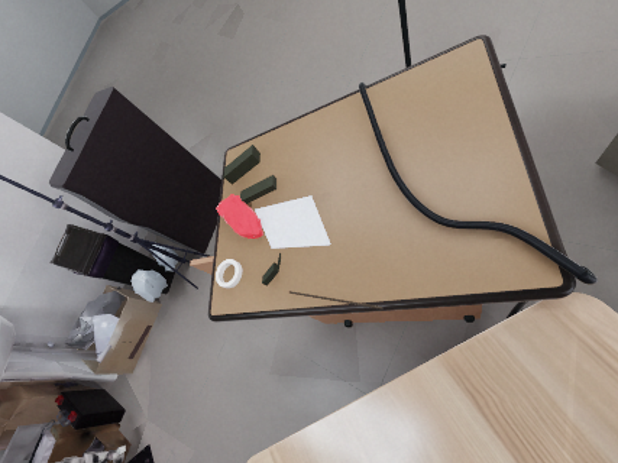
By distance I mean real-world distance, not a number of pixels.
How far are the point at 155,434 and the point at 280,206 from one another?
1606 millimetres

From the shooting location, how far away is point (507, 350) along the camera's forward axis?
38.8 centimetres

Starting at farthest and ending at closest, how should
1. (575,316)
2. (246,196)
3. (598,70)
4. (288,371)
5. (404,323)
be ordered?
1. (598,70)
2. (288,371)
3. (404,323)
4. (246,196)
5. (575,316)

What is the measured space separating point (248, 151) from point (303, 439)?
634 millimetres

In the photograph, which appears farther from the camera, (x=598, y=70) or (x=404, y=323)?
(x=598, y=70)

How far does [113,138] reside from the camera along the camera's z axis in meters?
1.214

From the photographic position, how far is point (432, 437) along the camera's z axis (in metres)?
0.370

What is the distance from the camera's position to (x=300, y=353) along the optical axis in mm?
1219

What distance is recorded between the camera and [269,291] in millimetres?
551

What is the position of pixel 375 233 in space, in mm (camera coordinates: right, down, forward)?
(111, 10, 514)

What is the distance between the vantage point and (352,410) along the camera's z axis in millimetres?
417

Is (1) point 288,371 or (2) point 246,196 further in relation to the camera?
(1) point 288,371

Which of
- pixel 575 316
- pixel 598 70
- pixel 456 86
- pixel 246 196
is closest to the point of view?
pixel 575 316

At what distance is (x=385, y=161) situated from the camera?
557 mm

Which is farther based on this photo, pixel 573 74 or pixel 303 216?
pixel 573 74

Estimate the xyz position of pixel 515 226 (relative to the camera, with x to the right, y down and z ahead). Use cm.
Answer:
(28.8, -0.1, 43.5)

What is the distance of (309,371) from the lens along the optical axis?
1170 mm

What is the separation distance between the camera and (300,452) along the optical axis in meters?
0.415

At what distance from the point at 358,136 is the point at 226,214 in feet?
1.125

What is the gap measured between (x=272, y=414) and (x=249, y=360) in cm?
27.4

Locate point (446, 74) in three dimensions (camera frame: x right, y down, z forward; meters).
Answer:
(0.246, -0.286, 0.595)

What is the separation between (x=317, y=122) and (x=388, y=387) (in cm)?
57.7

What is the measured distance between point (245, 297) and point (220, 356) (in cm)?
103.2
